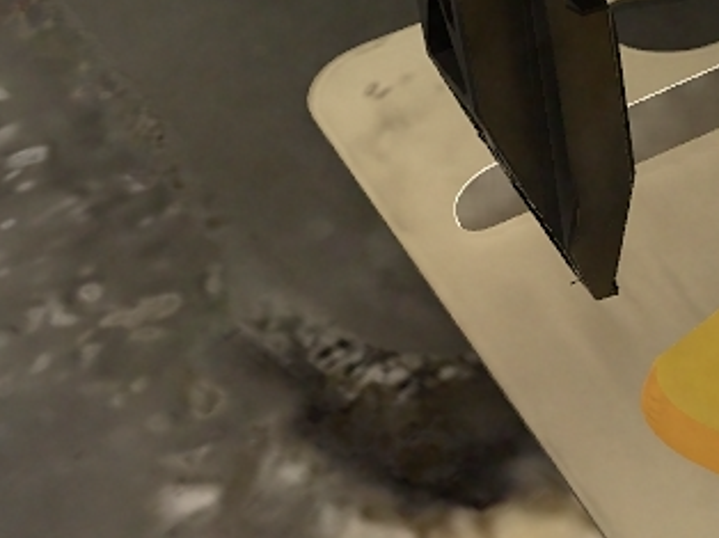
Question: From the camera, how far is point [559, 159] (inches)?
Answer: Roughly 7.1 inches.

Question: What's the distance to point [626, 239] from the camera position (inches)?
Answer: About 10.7 inches from the camera.

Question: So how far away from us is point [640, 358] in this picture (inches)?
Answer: I'd estimate 9.9 inches.

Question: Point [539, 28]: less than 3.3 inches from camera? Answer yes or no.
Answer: No.

